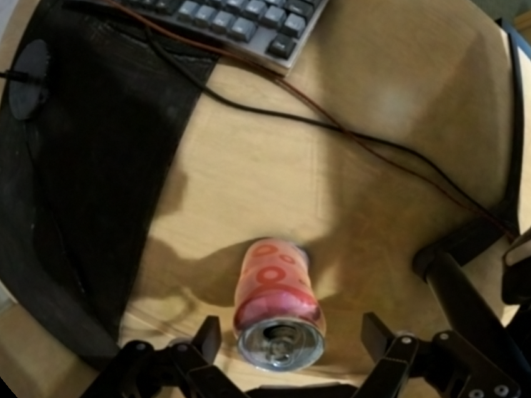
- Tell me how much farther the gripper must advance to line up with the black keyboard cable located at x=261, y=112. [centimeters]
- The approach depth from the fingertips to the black keyboard cable located at x=261, y=112 is about 6.3 centimeters.
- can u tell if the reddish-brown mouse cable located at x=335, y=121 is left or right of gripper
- Relative to the end effector, the reddish-brown mouse cable located at x=335, y=121 falls on the right.
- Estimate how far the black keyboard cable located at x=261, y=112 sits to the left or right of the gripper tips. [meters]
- The horizontal offset in the image from the tool tip to the black keyboard cable located at x=261, y=112 is 0.023 meters to the left.
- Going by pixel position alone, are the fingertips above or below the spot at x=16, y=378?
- The fingertips appear above the spot at x=16, y=378 in the frame.
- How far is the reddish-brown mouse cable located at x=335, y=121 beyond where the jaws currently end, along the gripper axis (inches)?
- Along the tool axis, the reddish-brown mouse cable located at x=335, y=121 sits beyond the tool tip by 2.4 inches.
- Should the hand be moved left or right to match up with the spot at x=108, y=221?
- To bring the tool in line with the spot at x=108, y=221, nudge it left.
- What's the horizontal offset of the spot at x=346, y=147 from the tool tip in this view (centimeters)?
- The left-right offset of the spot at x=346, y=147 with respect to the end effector is 5.8 centimeters to the right.
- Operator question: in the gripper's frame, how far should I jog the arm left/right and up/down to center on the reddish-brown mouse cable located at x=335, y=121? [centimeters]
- Aligning the claw with the reddish-brown mouse cable located at x=335, y=121 in the gripper's frame takes 4.5 centimeters to the right and 15.2 centimeters up.
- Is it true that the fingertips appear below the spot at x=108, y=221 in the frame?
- Yes.
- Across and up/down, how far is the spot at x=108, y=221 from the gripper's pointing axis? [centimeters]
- Aligning the claw with the spot at x=108, y=221 in gripper coordinates takes 20.6 centimeters to the left and 4.8 centimeters up.
